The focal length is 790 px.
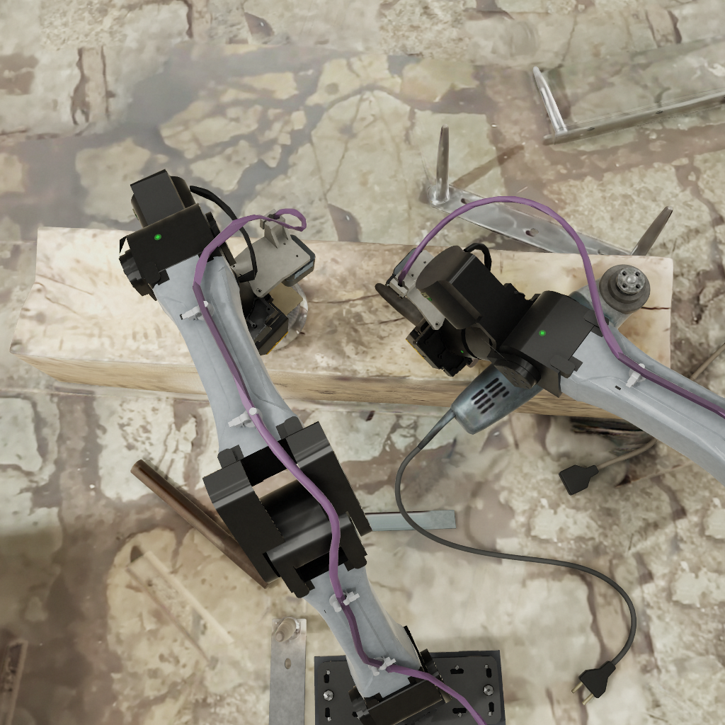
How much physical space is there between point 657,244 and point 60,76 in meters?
0.986

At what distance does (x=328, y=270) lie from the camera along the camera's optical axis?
39.99 inches

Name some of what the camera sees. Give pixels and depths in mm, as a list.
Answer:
- power cable (575, 481): 1051 mm
- teal angle grinder (498, 398): 903 mm
- metal bracket (283, 643): 1024 mm
- brown metal rod (237, 551): 1045 mm
- power cord (595, 684): 980 mm

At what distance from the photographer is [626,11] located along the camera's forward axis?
1.277 metres

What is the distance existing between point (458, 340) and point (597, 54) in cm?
69.3

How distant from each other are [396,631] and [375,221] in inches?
25.68

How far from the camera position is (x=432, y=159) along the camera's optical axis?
1.218 metres

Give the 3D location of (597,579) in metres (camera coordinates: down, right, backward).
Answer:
(0.281, 0.305, -1.028)

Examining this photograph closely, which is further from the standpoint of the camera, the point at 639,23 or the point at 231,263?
the point at 639,23

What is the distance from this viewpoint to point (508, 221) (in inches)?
46.35

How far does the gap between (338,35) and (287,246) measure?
0.623m

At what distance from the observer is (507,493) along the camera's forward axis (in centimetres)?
106.5

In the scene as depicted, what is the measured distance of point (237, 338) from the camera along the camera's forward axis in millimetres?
602

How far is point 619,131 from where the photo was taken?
121.5 centimetres

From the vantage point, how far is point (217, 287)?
2.050 feet

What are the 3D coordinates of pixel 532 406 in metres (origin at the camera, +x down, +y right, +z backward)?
(0.059, 0.226, -1.055)

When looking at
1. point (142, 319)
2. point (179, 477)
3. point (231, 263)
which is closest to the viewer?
point (231, 263)
